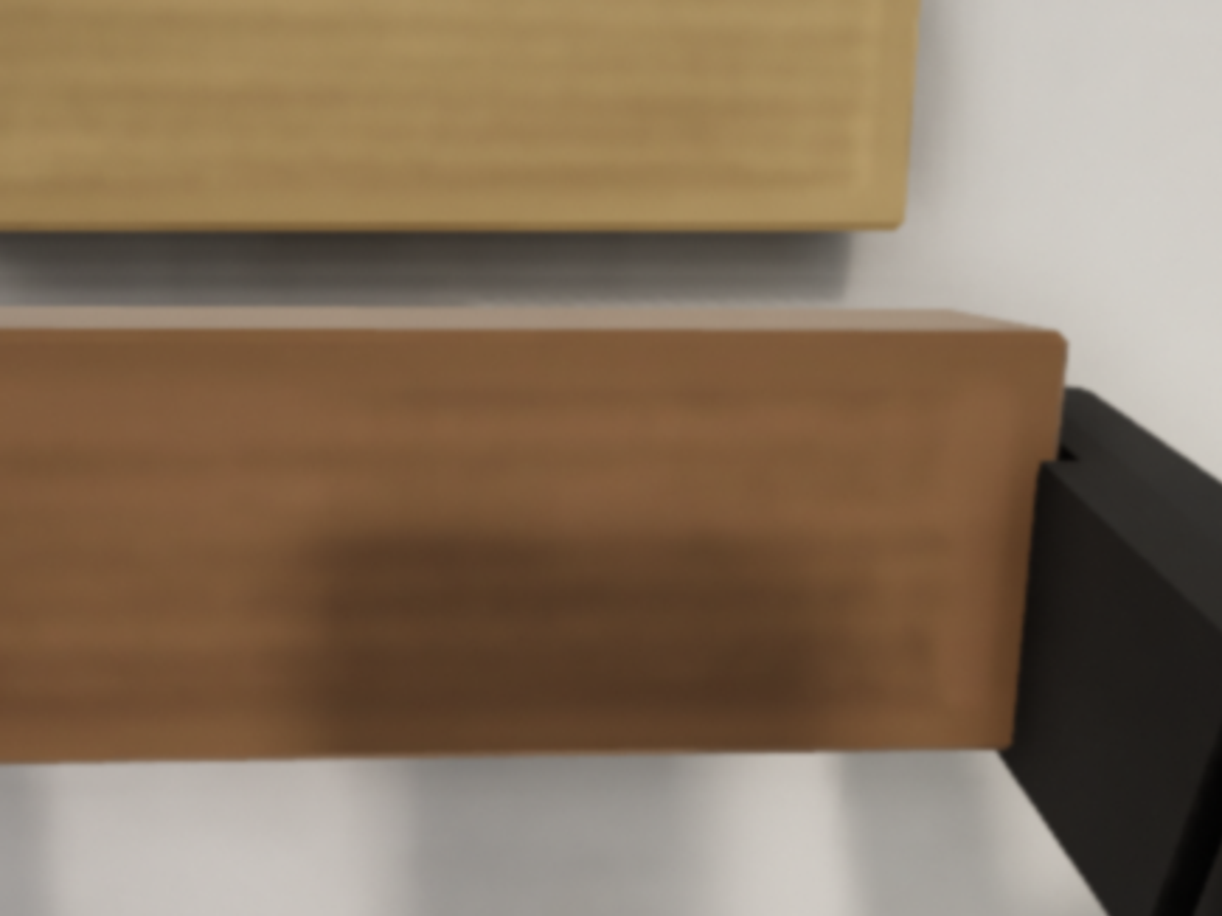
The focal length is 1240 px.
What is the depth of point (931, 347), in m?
0.06
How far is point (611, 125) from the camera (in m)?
0.08
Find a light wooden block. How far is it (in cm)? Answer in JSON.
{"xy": [714, 91], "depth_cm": 7.9}
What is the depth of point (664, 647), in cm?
6.2
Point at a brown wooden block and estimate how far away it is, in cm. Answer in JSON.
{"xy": [554, 453], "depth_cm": 6.0}
